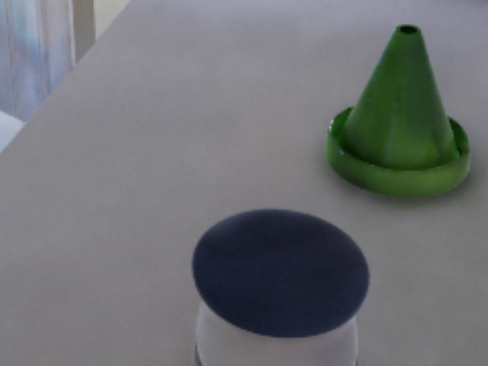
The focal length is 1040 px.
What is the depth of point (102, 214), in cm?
48.6
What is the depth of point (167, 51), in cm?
62.9
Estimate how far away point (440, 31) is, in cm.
63.8
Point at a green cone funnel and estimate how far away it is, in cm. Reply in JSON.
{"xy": [364, 139], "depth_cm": 49.6}
